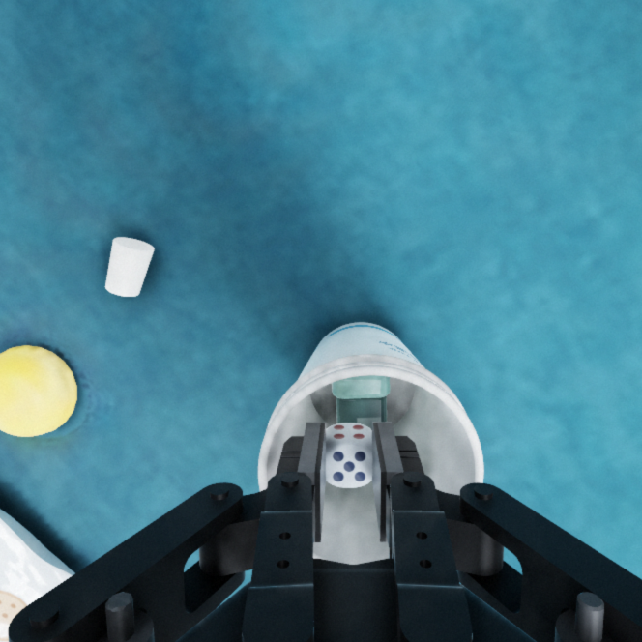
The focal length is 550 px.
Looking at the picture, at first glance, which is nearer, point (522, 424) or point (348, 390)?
point (348, 390)

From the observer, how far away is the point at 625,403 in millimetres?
281

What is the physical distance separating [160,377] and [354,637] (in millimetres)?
205

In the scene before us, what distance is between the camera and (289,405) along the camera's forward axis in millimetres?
177

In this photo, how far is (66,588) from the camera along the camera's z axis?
4.63 inches

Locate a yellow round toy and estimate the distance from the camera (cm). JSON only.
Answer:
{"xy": [25, 375], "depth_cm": 27.0}

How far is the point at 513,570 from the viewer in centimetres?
14.8

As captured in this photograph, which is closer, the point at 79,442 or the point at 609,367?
the point at 609,367

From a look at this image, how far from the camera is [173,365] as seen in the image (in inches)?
11.25

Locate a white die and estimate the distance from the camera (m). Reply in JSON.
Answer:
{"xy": [358, 464], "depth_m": 0.196}

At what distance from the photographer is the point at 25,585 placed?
28.9 centimetres

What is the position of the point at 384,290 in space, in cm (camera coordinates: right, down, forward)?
(3.2, -1.6, 27.2)

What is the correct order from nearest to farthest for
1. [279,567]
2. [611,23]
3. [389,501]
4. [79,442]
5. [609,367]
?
[279,567], [389,501], [611,23], [609,367], [79,442]

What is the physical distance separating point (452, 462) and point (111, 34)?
0.240 m

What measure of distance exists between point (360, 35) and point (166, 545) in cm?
22.2

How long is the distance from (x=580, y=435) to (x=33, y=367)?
27.7 cm

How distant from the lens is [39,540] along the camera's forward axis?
0.313 m

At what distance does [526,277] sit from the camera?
10.52 inches

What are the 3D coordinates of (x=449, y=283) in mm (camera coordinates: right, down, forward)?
(64, -19, 270)
